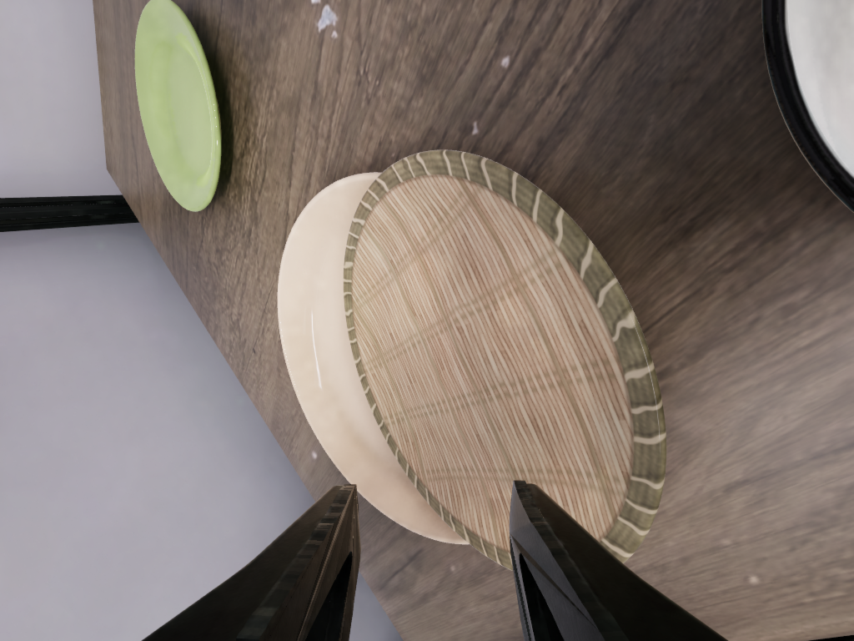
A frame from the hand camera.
Input: In camera terms, does the TCP go up or down to point at the round woven tableware seen at (x=456, y=303)?
Output: up
Input: sideways and vertical correction to aim the gripper at point (x=673, y=295) (inches)? Just the number. Use signs: + is right and up.
Output: [3.3, 1.3]
Input: Which way should I jog the tool to line it up with point (x=394, y=355), left or right?
Output: left
